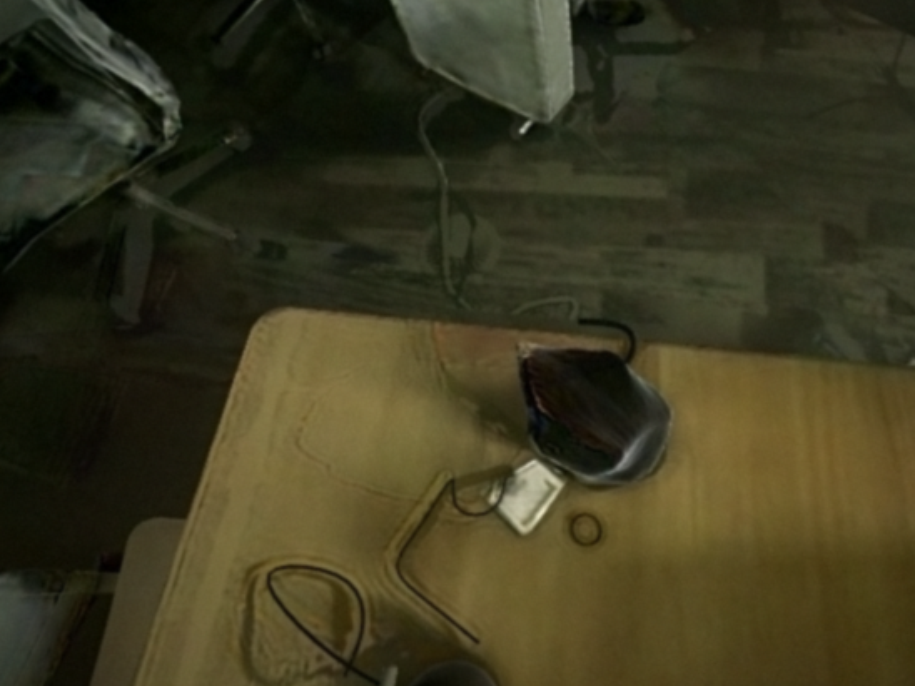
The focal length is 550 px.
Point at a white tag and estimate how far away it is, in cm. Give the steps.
Pixel: (540, 479)
Endpoints: (507, 519), (546, 464)
Size in pixels = √((546 - 507)² + (519 - 464)²) = 67 px
Real size ≈ 6.6 cm
Distance from the camera = focal length · real size / size in pixels = 550 · 6.6 / 67 = 54.2 cm
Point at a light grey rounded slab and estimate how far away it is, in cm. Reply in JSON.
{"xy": [473, 34], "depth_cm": 147.9}
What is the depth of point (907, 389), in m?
0.536
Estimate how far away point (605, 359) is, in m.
0.499
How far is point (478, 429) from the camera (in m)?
0.590
